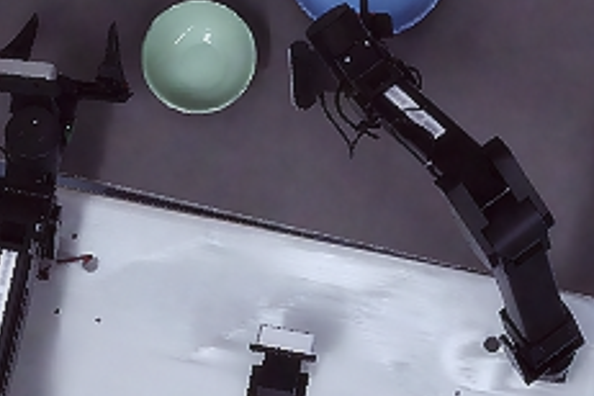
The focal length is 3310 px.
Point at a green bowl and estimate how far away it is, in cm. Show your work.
Position in the image: (204, 55)
Endpoints: (141, 56), (257, 56)
Apparent span = 257 - 141 = 116 px
Real span ≈ 13.5 cm
Depth = focal length × real span / apparent span = 3310 × 13.5 / 116 = 385.2 cm
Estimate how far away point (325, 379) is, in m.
3.82
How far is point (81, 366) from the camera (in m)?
3.82
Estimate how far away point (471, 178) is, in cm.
345.3
